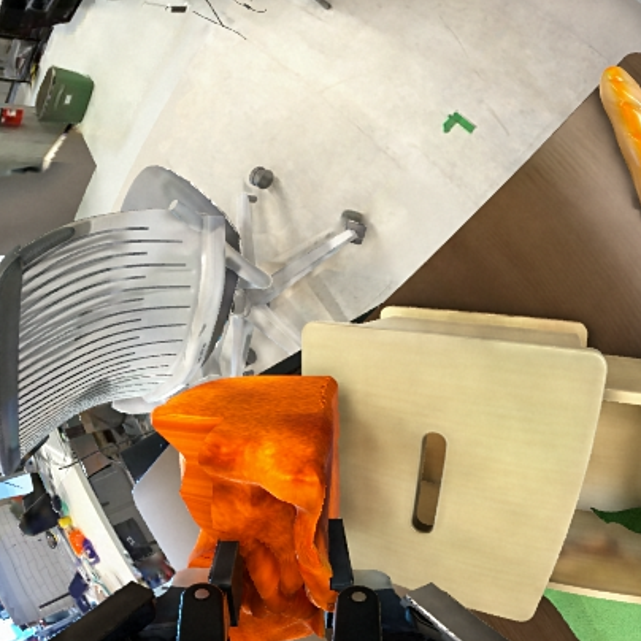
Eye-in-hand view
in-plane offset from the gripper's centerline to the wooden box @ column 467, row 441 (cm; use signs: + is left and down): (-8.2, -2.4)
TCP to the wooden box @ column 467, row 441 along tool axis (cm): 3.2
